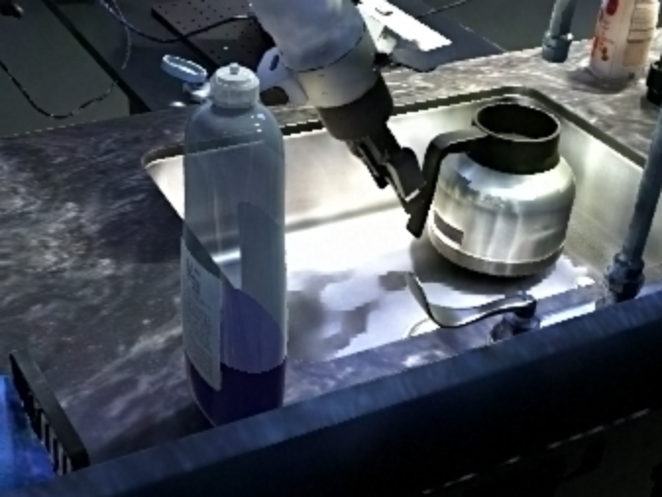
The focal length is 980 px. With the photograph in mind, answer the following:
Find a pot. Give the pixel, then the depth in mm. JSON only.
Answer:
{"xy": [490, 181], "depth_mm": 1107}

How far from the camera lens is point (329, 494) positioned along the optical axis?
61.9 cm

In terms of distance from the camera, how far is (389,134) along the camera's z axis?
993 mm

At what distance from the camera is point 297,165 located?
115.9 centimetres

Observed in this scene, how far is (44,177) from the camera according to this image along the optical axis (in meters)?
0.994

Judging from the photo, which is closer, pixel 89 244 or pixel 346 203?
pixel 89 244

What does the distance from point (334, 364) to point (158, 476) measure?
25.9 centimetres

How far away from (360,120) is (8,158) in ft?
1.210

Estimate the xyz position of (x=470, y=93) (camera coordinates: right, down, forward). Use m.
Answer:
(0.173, -0.192, 1.234)

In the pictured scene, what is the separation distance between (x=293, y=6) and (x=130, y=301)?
0.292 m

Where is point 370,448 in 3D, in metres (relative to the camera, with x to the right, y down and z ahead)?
(0.025, 0.126, 0.615)

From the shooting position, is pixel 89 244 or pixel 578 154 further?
pixel 578 154

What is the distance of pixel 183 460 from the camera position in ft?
1.802

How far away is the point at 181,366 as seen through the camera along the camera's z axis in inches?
30.05

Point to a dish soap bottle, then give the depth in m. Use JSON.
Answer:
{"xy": [248, 179], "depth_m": 0.588}

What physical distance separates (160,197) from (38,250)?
141mm

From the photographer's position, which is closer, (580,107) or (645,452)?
(645,452)

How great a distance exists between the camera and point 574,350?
66.8cm

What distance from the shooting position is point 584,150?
1.196m
